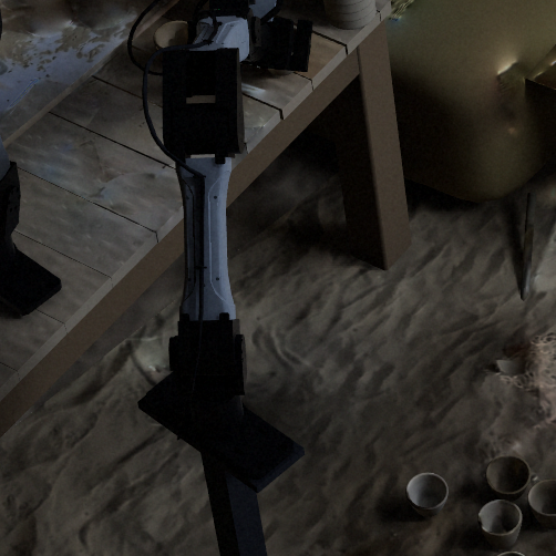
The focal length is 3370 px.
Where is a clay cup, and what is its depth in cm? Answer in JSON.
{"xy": [507, 474], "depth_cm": 458.2}
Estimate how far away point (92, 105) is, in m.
4.540
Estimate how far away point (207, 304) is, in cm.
399.8
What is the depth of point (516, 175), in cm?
490.8
